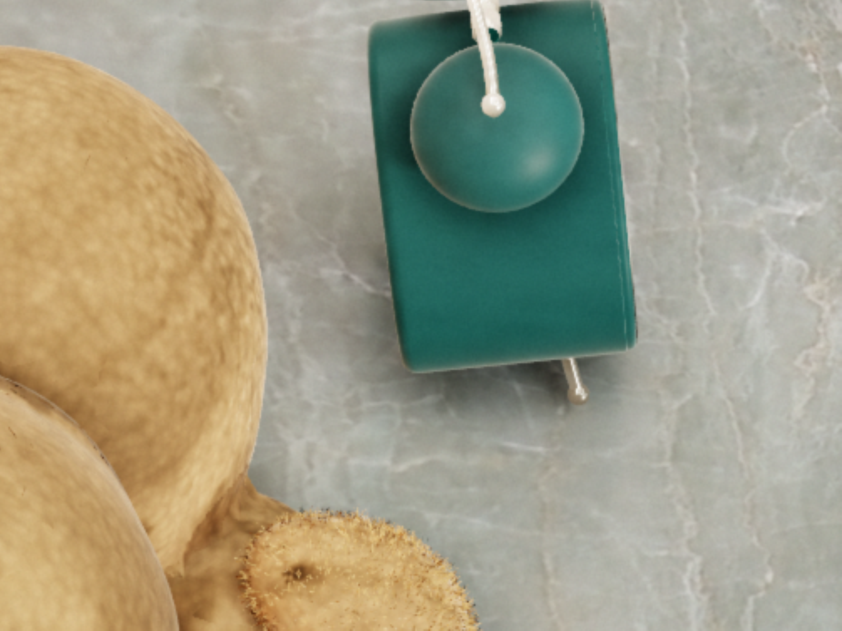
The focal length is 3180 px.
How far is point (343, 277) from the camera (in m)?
0.763
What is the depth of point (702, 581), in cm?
69.9
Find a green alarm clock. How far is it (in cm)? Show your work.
Position in the image: (469, 161)
Endpoints: (376, 162), (619, 138)
Size in the image = √((619 − 376)² + (162 − 138)²) = 244 px
True size ≈ 5.3 cm
Distance = focal length × true size ÷ size in the image = 3180 × 5.3 ÷ 244 = 69.1 cm
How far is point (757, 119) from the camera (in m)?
0.807
